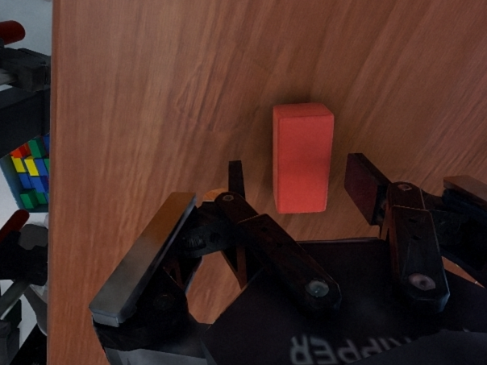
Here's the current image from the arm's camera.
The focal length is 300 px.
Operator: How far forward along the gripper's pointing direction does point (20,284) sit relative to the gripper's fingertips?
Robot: 116mm
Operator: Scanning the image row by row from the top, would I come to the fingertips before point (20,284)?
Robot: Yes
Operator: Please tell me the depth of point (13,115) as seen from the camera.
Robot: 424mm
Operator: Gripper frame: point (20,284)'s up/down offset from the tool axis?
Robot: 215mm down
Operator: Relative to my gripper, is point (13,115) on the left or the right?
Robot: Left
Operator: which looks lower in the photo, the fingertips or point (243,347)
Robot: Point (243,347)
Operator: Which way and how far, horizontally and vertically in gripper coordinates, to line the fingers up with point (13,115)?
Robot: 337mm left, then 44mm down
